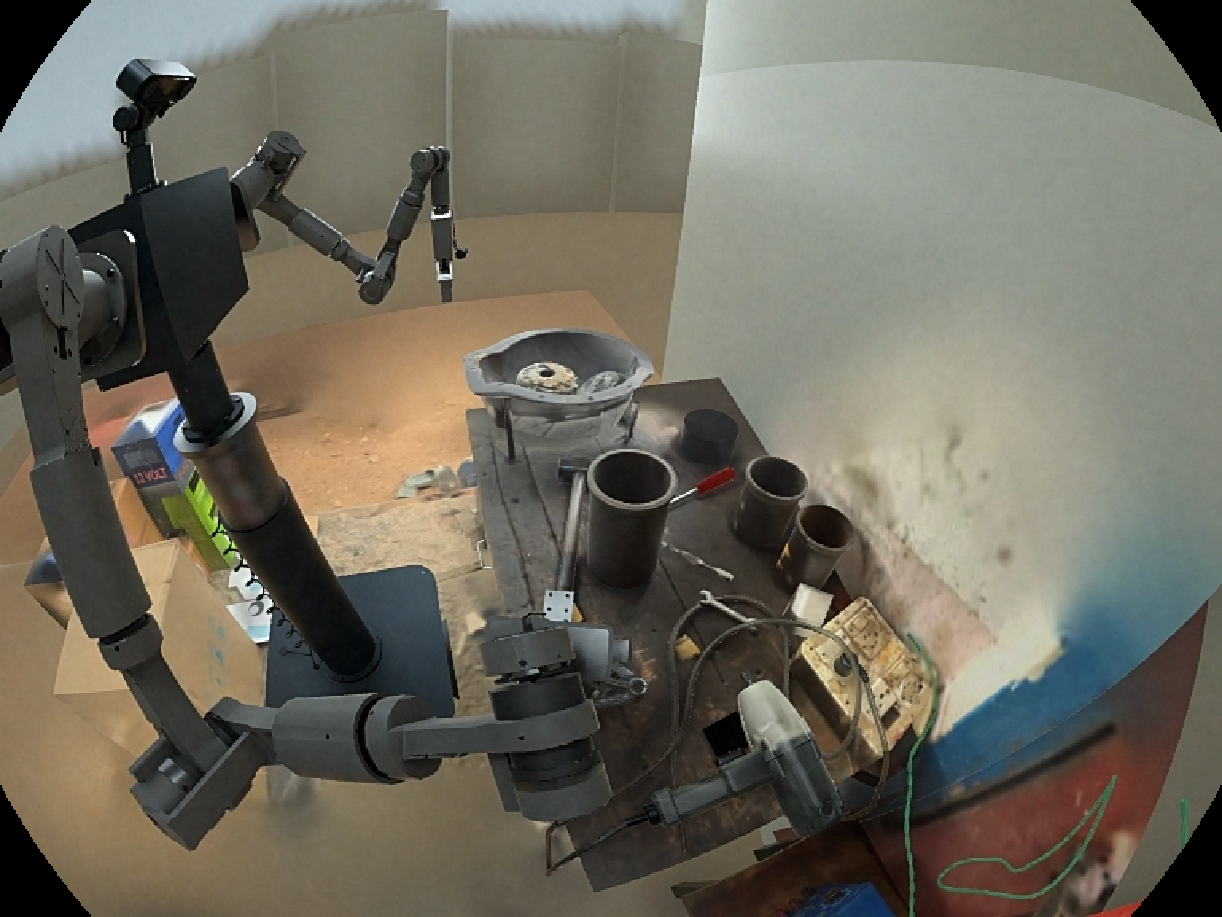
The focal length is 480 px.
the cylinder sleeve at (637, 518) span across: 108 millimeters.
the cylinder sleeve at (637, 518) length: 211 millimeters.
